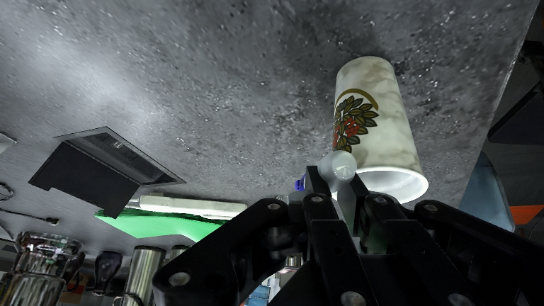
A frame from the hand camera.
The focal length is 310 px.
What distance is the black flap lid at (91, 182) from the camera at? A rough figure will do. 63cm or so.
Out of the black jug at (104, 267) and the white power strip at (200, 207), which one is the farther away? The black jug is deeper.
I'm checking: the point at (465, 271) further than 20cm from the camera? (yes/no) No
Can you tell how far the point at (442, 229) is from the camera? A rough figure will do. Its depth is about 12cm.
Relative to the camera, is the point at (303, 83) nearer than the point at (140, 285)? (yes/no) Yes
